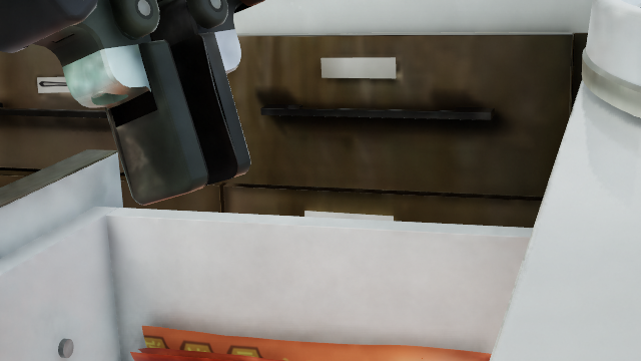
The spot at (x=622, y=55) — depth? roughly 35.5 centimeters
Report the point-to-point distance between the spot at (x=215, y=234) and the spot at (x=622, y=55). roughly 21.4 centimeters
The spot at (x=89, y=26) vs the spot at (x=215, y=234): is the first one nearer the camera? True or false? true
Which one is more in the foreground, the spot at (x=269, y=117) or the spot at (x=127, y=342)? the spot at (x=127, y=342)
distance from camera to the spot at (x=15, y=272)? roughly 42.4 centimeters
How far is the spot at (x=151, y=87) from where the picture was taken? roughly 23.7 centimeters
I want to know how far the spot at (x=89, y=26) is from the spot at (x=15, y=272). roughly 22.7 centimeters
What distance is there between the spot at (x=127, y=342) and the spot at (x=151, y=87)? roughly 30.0 centimeters
